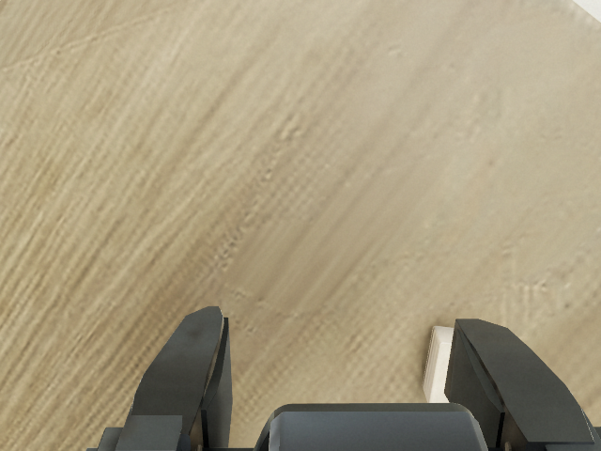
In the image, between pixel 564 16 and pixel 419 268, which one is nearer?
pixel 564 16

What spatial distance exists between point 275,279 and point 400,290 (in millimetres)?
52

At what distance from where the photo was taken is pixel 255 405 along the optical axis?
0.290 m

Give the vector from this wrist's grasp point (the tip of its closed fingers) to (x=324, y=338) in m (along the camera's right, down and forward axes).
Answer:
(0.000, 0.016, 0.118)

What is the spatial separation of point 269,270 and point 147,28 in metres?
0.105

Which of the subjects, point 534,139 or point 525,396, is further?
point 534,139

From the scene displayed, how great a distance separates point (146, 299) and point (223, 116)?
0.083m

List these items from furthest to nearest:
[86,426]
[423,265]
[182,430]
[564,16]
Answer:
[86,426]
[423,265]
[564,16]
[182,430]

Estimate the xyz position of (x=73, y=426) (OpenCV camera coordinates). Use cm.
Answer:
(-10.1, 8.9, 29.4)

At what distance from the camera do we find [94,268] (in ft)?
0.900

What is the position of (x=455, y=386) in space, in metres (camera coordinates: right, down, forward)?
(0.036, 0.038, 0.155)

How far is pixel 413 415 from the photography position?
0.090m

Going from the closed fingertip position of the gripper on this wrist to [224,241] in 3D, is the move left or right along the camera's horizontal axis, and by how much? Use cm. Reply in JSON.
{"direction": "left", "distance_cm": 4.1}

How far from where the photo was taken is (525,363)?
138 mm

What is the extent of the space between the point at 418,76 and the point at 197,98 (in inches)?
3.33

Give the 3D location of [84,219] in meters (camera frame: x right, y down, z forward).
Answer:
(-0.087, -0.002, 0.269)

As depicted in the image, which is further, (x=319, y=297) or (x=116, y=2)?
(x=319, y=297)

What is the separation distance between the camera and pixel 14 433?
0.971ft

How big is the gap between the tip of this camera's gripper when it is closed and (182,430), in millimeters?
55

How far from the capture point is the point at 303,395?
11.36 inches

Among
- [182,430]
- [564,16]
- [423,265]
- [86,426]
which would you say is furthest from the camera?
[86,426]

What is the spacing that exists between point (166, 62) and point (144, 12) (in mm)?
19

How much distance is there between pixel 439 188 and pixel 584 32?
3.07 inches

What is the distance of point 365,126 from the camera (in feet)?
0.843

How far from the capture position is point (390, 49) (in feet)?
0.817

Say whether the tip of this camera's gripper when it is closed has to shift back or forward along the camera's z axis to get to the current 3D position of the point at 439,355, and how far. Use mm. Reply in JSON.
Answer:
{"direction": "forward", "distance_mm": 100}

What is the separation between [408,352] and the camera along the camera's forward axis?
282 millimetres
